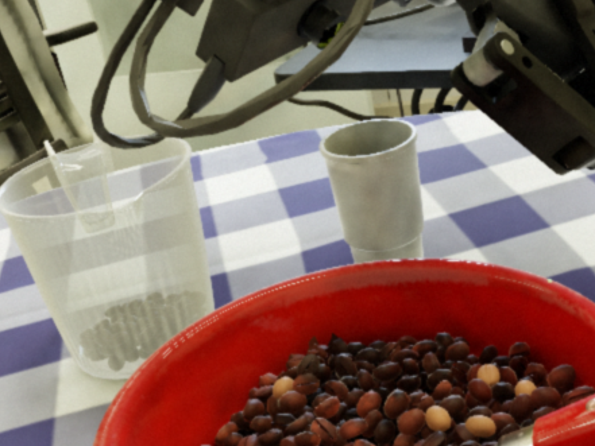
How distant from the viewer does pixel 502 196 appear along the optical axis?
19.28 inches

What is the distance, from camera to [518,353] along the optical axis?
30.7 centimetres

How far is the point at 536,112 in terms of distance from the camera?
31.3cm

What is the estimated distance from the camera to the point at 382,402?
1.014ft

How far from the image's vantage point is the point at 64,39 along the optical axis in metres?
1.435

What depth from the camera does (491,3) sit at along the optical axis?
324 mm

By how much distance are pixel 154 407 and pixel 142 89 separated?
10.5 cm

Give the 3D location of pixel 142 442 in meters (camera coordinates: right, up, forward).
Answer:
(-0.048, -0.068, 0.288)

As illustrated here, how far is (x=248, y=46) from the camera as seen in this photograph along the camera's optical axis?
1.198 feet

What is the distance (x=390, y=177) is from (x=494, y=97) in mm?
88

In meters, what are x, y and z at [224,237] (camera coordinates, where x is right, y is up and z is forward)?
(-0.040, -0.008, 0.511)

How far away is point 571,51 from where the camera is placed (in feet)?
1.084

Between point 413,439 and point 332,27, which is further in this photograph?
point 332,27

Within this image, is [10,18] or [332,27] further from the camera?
[10,18]

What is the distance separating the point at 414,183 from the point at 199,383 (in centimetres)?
14.6

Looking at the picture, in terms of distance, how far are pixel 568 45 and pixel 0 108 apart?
3.744 ft

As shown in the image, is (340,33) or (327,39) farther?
(327,39)
